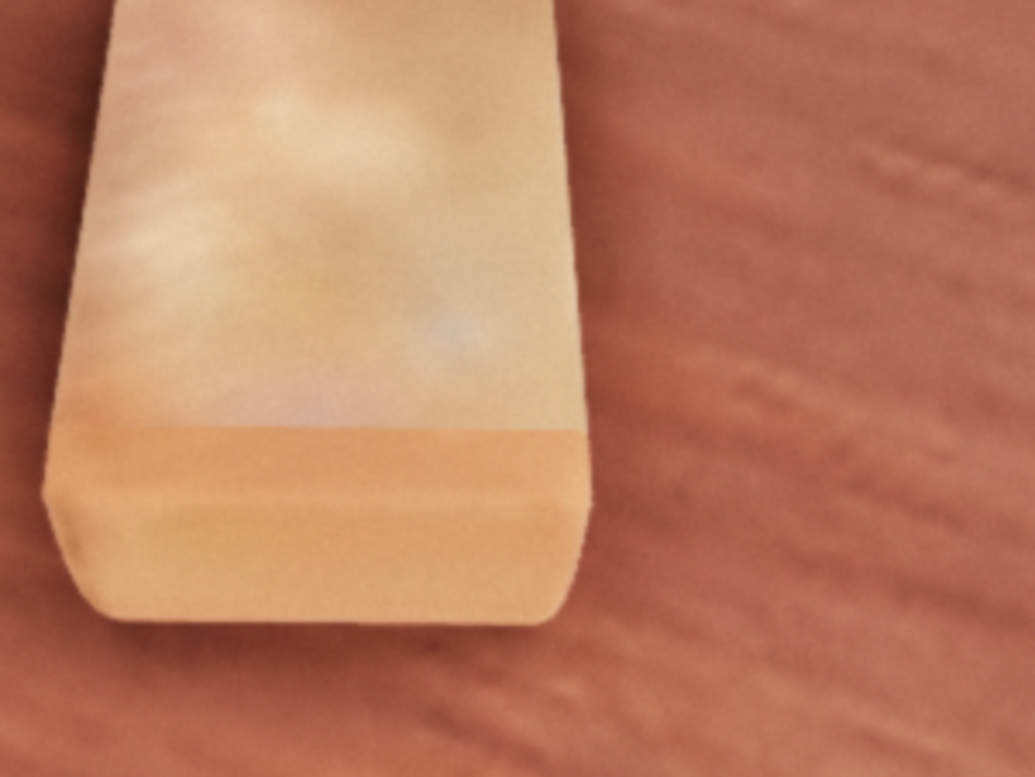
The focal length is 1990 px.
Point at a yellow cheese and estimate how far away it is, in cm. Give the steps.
Location: (273, 328)
Edge pixels: (72, 282), (577, 287)
Size in pixels = sqrt((577 - 72)**2 + (287 - 282)**2) = 505 px
Actual size ~ 3.7 cm
Depth = focal length * actual size / size in pixels = 1990 * 3.7 / 505 = 14.6 cm
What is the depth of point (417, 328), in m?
0.14
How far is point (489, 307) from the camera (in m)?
0.15
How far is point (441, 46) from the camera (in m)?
0.16
